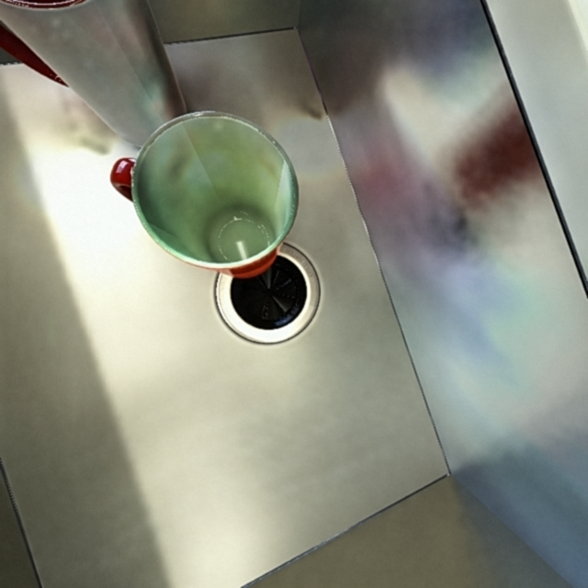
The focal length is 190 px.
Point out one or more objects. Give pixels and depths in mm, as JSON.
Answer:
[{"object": "red mug", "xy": [243, 197], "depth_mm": 183}]

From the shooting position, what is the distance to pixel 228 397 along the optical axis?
0.656 ft

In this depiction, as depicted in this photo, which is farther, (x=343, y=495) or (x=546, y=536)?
(x=343, y=495)

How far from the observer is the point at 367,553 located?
184 millimetres

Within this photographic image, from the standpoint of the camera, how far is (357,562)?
0.180 meters

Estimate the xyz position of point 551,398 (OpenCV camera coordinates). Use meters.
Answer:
(0.152, 0.062, 0.112)

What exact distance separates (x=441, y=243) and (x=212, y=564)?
36.6 centimetres

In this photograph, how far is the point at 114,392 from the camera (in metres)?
0.185

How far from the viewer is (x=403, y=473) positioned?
0.219 meters

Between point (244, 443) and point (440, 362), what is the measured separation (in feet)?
0.705

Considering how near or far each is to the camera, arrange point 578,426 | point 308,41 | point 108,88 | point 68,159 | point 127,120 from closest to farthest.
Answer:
1. point 578,426
2. point 108,88
3. point 127,120
4. point 68,159
5. point 308,41

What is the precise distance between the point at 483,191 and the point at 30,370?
0.385 metres

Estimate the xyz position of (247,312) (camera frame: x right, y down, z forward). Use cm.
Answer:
(-5.7, 2.3, 23.1)

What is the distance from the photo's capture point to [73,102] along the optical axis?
0.634 ft

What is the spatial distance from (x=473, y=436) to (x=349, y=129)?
1.071 feet

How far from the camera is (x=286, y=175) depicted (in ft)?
0.396

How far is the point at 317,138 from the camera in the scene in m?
0.227
